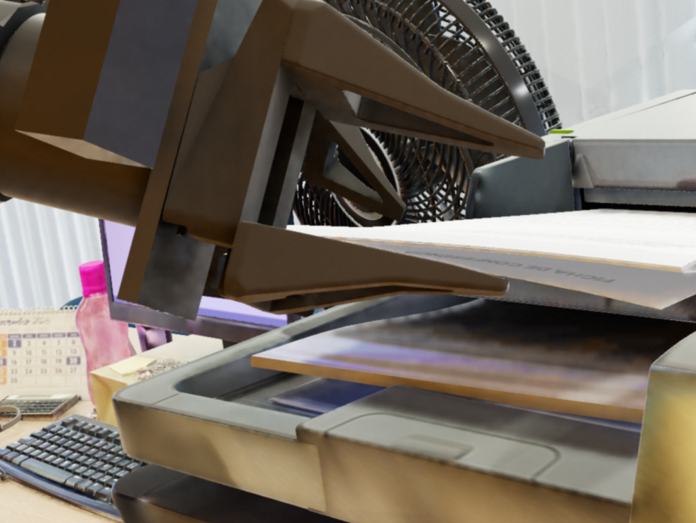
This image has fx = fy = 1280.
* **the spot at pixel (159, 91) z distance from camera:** 30 cm
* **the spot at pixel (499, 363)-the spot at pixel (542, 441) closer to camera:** the spot at pixel (542, 441)
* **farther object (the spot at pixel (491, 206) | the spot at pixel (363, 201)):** the spot at pixel (363, 201)
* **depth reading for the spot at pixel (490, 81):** 136 cm
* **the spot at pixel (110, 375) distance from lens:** 181 cm
